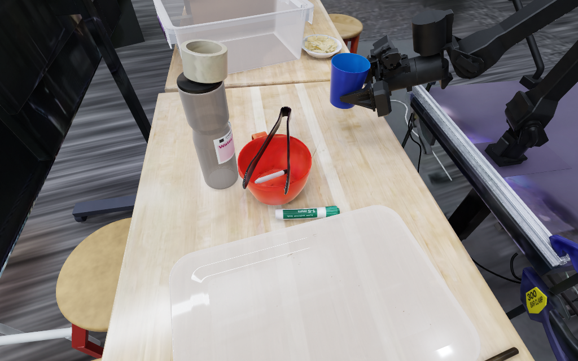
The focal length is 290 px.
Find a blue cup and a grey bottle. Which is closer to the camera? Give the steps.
Blue cup: pixel (345, 64), depth ~ 65.5 cm
Grey bottle: pixel (209, 131), depth ~ 47.9 cm
Depths: 47.9 < 65.5
Closer to the camera: grey bottle
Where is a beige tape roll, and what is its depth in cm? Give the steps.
Location: (210, 64)
Edges: (182, 61), (227, 60)
Size in the image = sqrt((227 - 182)**2 + (61 - 60)**2) = 45 px
Actual size ~ 6.3 cm
Distance = focal length * actual size / size in the image = 290 * 6.3 / 45 = 40.6 cm
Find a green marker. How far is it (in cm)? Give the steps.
Location: (303, 213)
Edges: (275, 214), (326, 212)
Size in the image = sqrt((326 - 275)**2 + (214 - 212)**2) = 51 px
Actual size ~ 9.4 cm
Distance = focal length * actual size / size in the image = 290 * 9.4 / 51 = 53.5 cm
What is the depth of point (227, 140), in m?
0.513
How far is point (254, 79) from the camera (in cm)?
87.6
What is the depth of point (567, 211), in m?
0.634
